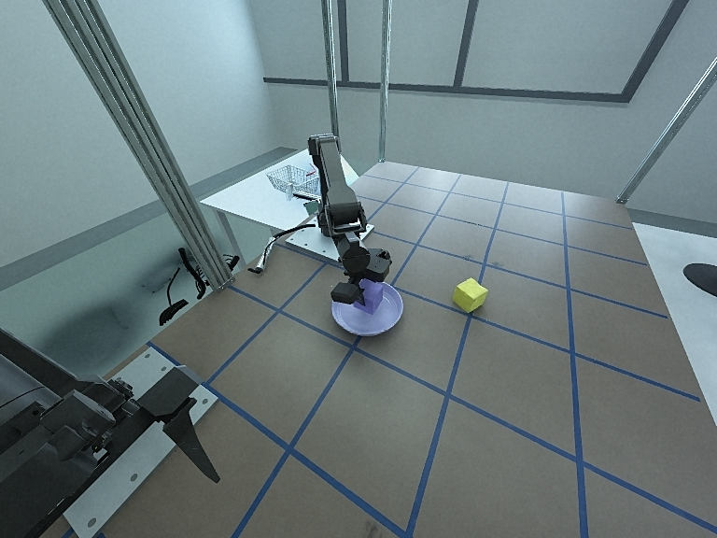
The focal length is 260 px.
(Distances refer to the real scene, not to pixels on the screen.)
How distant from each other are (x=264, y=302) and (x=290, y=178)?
41.99 inches

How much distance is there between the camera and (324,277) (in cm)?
83.5

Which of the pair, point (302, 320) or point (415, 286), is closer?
point (302, 320)

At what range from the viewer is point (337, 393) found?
0.564m

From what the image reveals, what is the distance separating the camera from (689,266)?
0.951 meters

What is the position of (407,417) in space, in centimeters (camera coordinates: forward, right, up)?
(52.5, 10.0, -30.5)

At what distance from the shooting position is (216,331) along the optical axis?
2.272ft

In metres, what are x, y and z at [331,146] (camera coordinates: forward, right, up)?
(0.591, -0.061, 0.283)

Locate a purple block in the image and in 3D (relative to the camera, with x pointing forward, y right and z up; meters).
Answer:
(376,292), at (0.653, 0.046, -0.061)

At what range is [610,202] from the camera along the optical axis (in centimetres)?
115.2

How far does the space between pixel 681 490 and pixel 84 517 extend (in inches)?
39.09

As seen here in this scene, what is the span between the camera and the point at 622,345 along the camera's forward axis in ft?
2.081

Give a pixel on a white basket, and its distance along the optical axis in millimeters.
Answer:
(283,190), 1465 millimeters

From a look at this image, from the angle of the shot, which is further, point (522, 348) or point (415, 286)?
point (415, 286)

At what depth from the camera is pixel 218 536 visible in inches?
16.00

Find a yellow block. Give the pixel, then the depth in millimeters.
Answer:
(465, 294), 696 millimeters

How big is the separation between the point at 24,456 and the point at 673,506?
804mm

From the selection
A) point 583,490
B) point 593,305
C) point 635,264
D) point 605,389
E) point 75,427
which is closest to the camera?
point 75,427

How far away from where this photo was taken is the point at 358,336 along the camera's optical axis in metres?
0.669

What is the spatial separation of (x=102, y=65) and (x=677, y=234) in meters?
1.947
